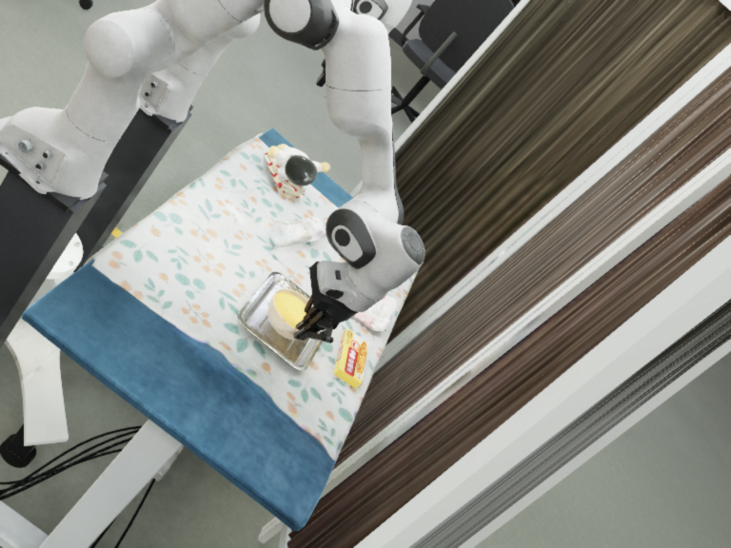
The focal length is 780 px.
Q: Which of these is closer to the viewer: pixel (62, 313) or the plush doll seen at (287, 157)?
A: pixel (62, 313)
Q: Which is further into the scene, the clear water bottle seen at (307, 233) or pixel (140, 257)?
A: the clear water bottle seen at (307, 233)
Q: the depth at pixel (273, 189)?
A: around 2.05 meters
Q: I need the depth offset of pixel (341, 364) relative to pixel (112, 83), please.
A: around 0.33 meters
Q: How distant is the clear water bottle seen at (307, 233) from pixel (140, 257)?
A: around 0.49 meters
Q: What's the z-distance of pixel (42, 539) from the camera?
A: around 1.75 meters
